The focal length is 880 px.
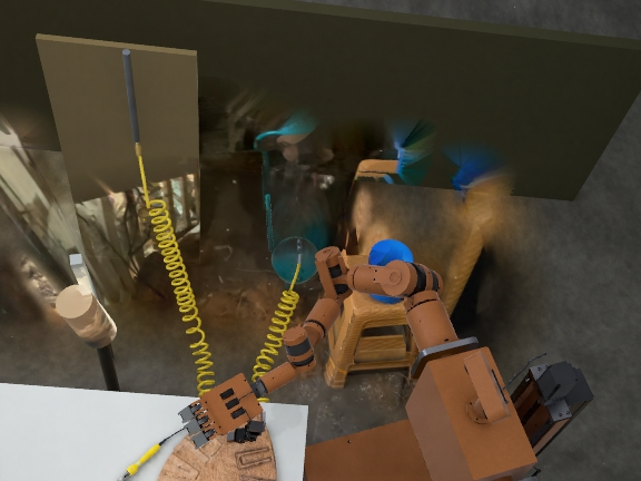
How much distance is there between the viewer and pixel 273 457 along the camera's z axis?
2.439 meters

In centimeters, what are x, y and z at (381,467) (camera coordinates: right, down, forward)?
(19.6, 73.1, 284.3)

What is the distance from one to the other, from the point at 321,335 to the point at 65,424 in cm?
74.4

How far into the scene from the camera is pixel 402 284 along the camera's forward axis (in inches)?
87.63

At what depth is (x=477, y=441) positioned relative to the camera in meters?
1.995

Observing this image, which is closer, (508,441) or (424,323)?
(508,441)

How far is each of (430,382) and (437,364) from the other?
4.9 centimetres

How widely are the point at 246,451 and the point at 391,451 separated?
623 millimetres

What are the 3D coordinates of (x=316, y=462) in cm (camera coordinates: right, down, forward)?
(-1.2, 71.2, 282.9)

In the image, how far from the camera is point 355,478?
2815mm

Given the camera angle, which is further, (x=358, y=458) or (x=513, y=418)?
(x=358, y=458)

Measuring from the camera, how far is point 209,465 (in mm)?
2412

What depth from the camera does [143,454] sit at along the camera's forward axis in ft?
7.922

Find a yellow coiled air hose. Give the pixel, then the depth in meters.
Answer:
(177, 263), 3.137 meters

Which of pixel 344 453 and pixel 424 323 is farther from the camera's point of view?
pixel 344 453

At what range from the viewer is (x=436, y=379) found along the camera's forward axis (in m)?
2.065

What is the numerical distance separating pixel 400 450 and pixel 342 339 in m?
0.443

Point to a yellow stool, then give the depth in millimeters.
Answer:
(368, 318), 2986 millimeters

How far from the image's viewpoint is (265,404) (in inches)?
99.39
